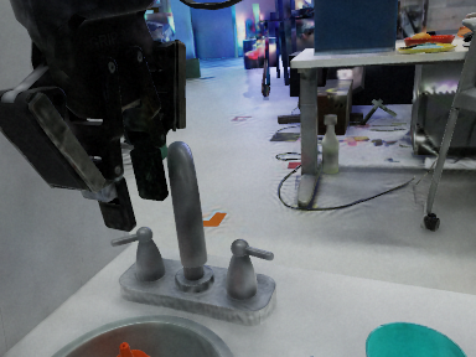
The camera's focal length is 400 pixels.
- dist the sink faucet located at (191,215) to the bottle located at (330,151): 168.6 centimetres
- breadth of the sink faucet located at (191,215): 1.9 centimetres
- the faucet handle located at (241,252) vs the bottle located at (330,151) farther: The bottle
